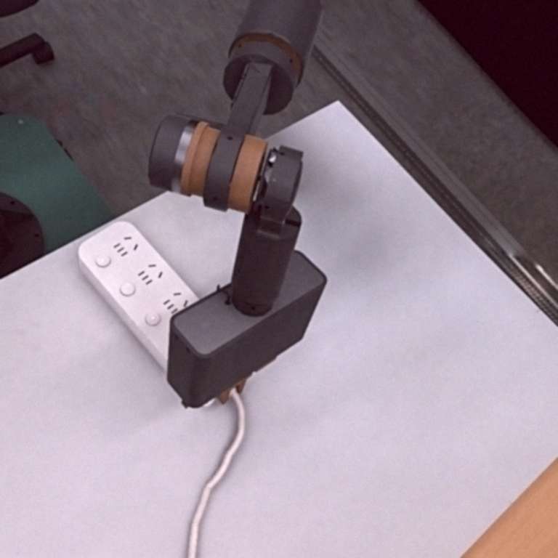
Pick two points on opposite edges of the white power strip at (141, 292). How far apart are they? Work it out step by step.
True span ≈ 7.3 cm
Edges: (117, 313), (171, 268)
Span in the image = √((171 - 117)² + (313 - 268)²) = 70 px
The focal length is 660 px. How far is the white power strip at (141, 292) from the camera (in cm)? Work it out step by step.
Depth = focal length · true span / span in the image = 660 · 7.3 / 70 = 68.8 cm
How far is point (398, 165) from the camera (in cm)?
85.9
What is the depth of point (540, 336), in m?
0.777
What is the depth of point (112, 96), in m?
1.729
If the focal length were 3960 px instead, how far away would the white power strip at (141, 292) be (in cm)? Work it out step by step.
Depth = focal length · true span / span in the image = 3960 · 7.3 / 70 = 413.0 cm
